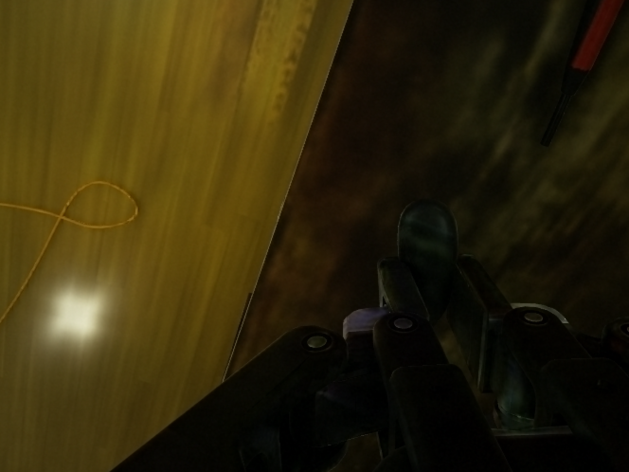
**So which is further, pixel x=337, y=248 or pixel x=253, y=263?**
pixel x=253, y=263

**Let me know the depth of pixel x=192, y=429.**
9.4 cm

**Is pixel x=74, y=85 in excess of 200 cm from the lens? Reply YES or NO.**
NO

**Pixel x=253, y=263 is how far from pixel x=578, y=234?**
96.0 cm

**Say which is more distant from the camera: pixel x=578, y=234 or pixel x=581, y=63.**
pixel x=578, y=234

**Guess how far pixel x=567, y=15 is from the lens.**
16.1 cm

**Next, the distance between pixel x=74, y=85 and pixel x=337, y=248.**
91.0 cm

